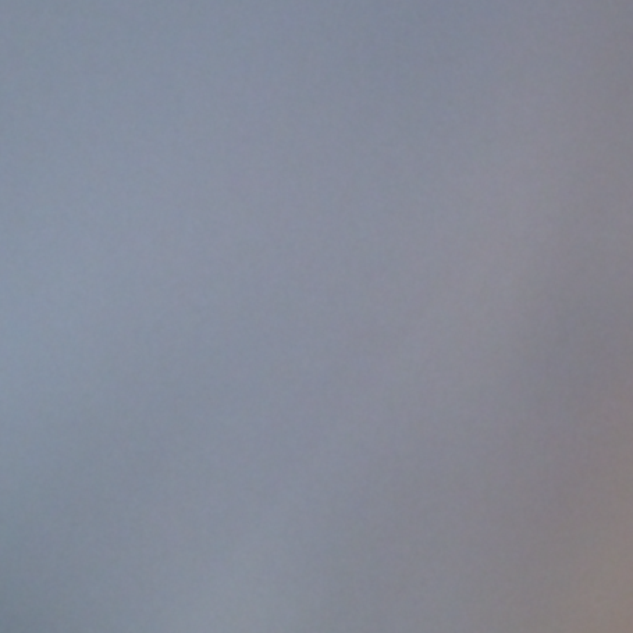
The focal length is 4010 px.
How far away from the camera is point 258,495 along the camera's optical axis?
202.9 centimetres

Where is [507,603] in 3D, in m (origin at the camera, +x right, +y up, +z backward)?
(0.104, -0.156, -2.191)

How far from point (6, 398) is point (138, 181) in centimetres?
12.0

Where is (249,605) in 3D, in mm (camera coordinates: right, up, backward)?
(-34, -149, -2062)

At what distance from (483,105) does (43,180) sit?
266 mm

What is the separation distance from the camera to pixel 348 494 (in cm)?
207.1

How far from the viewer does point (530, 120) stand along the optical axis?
2029mm

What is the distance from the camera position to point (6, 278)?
1.86 meters

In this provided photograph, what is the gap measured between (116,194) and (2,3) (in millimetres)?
133

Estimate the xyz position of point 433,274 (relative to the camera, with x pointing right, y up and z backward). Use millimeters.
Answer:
(59, 21, -2036)

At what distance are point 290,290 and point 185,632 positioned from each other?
0.19 m

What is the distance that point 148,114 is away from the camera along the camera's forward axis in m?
1.86

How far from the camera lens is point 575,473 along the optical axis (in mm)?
2177

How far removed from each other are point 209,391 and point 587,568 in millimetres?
336

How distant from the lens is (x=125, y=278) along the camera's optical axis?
1.90 m

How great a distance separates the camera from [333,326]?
79.01 inches

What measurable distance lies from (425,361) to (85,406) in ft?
0.71

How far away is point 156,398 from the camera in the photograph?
195.3 cm
